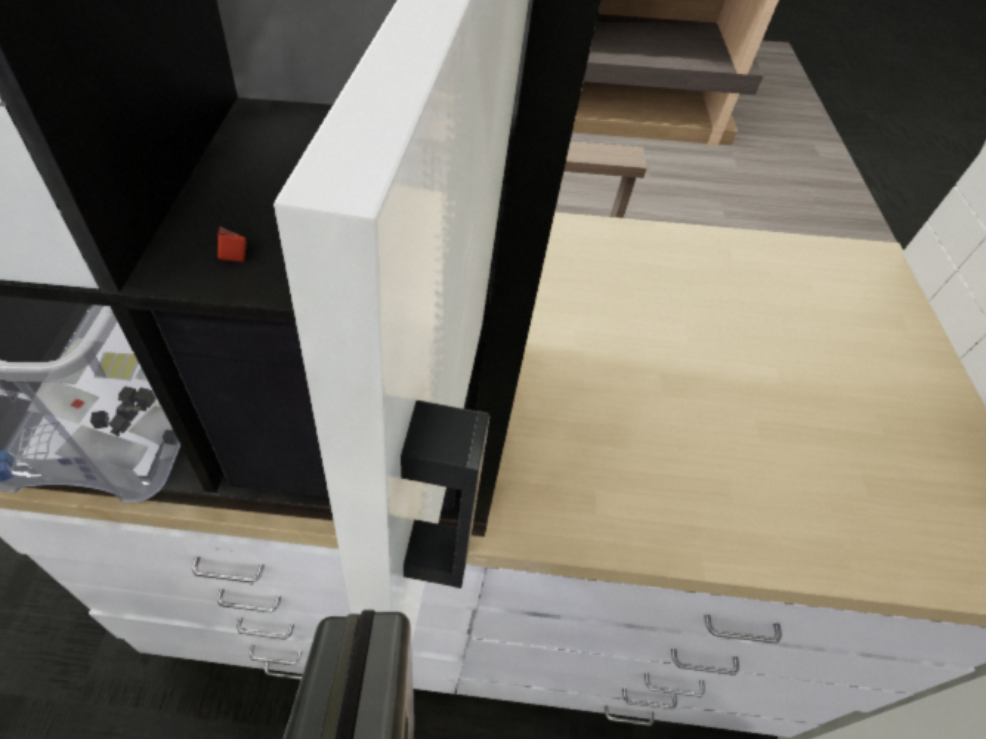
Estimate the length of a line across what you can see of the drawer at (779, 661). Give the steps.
Physical size ~ 78.7 cm
Endpoints: (473, 623), (946, 682)
Size in pixels = sqrt((946 - 473)**2 + (682 - 623)**2) = 477 px
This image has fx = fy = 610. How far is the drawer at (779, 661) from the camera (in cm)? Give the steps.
Distance from the camera = focal length * physical size / size in pixels = 610 * 78.7 / 477 = 100.6 cm
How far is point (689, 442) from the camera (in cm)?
96.5
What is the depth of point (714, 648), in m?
1.019
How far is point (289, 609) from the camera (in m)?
1.128
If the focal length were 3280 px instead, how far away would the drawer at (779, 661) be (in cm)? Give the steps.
Distance from the camera = focal length * physical size / size in pixels = 3280 * 78.7 / 477 = 541.2 cm
